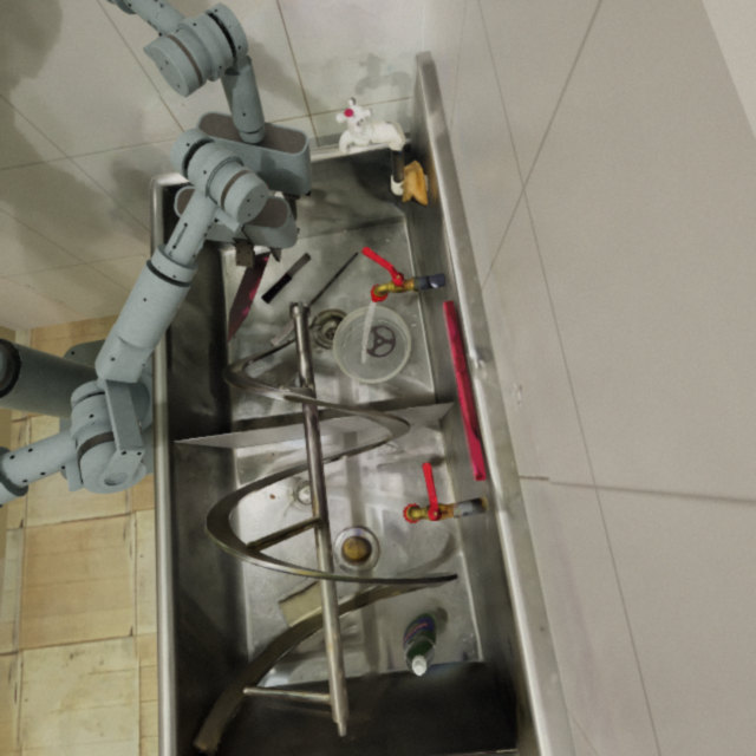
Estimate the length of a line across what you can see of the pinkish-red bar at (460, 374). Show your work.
Actual size: about 30.2 cm
Edge pixels: (447, 301), (479, 480)
Size in pixels = sqrt((479 - 447)^2 + (480 - 301)^2) = 182 px
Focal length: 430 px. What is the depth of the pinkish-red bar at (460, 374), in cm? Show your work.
Depth = focal length * actual size / size in pixels = 430 * 30.2 / 182 = 71.4 cm
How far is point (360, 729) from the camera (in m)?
0.868
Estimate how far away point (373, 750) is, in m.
0.800
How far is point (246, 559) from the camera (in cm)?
67.1
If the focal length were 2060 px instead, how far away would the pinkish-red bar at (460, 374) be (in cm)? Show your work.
Depth = focal length * actual size / size in pixels = 2060 * 30.2 / 182 = 341.8 cm
